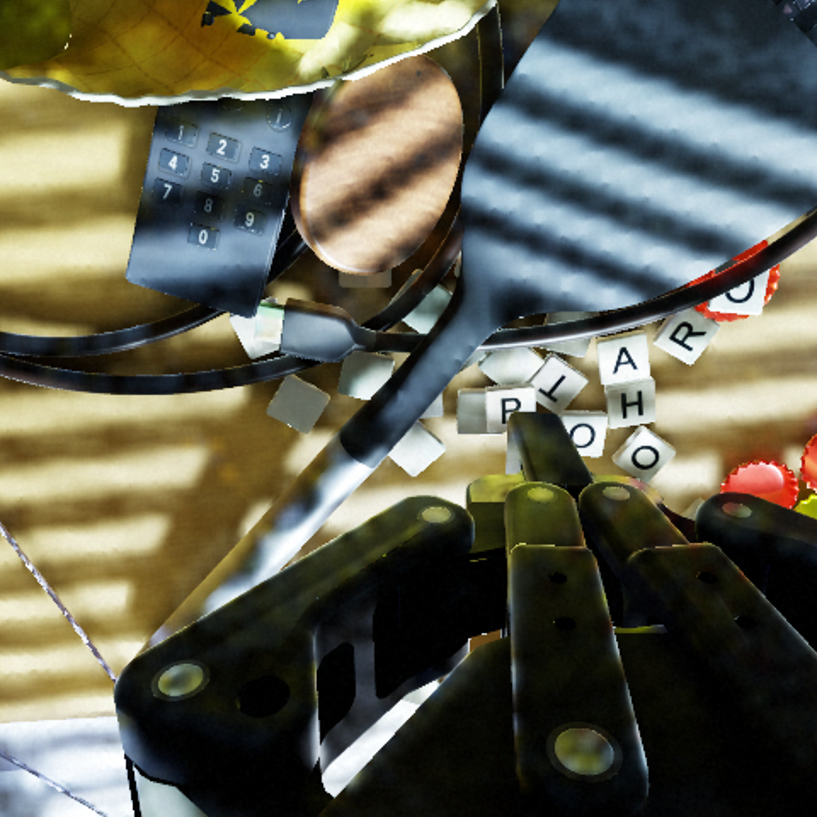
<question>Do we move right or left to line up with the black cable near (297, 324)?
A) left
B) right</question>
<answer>A) left</answer>
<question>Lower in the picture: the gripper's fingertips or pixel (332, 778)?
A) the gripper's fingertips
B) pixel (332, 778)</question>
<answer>B) pixel (332, 778)</answer>
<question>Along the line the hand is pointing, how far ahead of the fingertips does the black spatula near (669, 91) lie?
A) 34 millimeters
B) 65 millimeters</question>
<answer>B) 65 millimeters</answer>
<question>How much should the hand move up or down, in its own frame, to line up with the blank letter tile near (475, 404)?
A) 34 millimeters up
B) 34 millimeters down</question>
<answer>B) 34 millimeters down</answer>
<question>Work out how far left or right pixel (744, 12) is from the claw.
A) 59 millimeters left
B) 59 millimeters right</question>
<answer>B) 59 millimeters right</answer>
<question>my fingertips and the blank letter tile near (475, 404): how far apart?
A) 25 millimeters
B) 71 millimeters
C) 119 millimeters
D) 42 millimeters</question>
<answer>C) 119 millimeters</answer>
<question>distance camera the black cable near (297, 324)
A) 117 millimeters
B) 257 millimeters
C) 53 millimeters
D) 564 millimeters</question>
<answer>B) 257 millimeters</answer>
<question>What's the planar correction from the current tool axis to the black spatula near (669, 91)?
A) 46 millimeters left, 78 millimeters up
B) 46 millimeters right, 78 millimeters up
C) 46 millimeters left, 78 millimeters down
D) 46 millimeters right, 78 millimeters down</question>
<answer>B) 46 millimeters right, 78 millimeters up</answer>
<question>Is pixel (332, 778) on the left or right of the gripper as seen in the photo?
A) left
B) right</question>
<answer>A) left</answer>
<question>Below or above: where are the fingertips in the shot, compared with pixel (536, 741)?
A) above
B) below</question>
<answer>A) above</answer>
